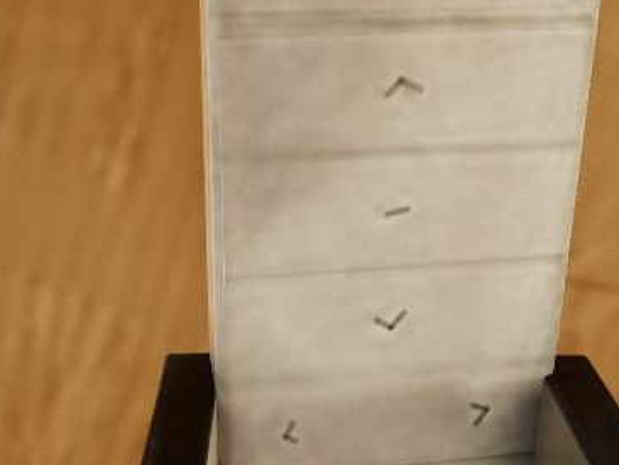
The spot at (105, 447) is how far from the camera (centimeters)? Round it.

19cm

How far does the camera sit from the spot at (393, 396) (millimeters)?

110mm

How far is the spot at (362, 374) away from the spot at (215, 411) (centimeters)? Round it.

2cm

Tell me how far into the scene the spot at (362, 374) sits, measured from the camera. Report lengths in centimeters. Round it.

11cm

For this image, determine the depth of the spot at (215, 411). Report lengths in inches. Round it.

4in

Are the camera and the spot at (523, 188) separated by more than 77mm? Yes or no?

yes

